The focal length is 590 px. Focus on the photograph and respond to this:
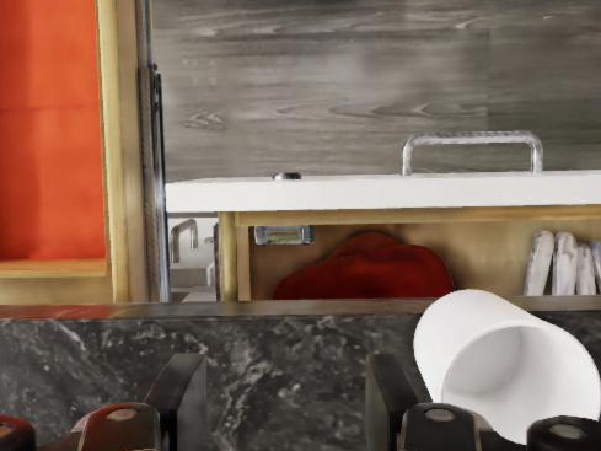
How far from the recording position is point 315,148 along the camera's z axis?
1.192m

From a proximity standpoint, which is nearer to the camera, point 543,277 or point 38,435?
point 38,435

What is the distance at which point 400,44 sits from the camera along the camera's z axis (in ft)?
3.835

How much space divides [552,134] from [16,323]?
1094mm

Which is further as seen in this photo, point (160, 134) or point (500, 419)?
point (160, 134)

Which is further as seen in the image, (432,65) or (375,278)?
(432,65)

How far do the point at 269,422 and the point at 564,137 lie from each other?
3.392ft

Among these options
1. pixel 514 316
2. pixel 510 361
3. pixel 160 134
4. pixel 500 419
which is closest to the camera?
pixel 514 316

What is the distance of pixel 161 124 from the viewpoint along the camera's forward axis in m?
0.478

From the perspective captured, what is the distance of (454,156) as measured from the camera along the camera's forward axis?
119.0 cm

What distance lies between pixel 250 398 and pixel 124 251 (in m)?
0.142

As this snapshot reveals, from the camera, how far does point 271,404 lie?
35.2 centimetres

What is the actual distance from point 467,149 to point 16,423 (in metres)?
1.173

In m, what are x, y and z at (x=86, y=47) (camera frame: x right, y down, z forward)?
(-0.170, -0.142, 0.471)

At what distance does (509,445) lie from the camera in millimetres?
99

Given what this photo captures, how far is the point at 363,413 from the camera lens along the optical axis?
0.352 metres

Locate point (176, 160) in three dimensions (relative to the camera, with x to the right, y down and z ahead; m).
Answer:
(-0.250, -0.131, 1.197)

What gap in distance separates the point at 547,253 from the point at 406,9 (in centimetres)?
81.4

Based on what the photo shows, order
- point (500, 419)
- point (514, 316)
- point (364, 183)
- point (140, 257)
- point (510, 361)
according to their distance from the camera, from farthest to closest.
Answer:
point (140, 257) → point (364, 183) → point (510, 361) → point (500, 419) → point (514, 316)

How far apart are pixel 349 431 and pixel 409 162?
0.212 m

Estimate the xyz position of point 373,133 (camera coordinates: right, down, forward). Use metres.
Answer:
(0.145, -0.184, 1.187)

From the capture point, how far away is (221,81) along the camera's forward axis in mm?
1180

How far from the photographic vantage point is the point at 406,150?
0.464 meters
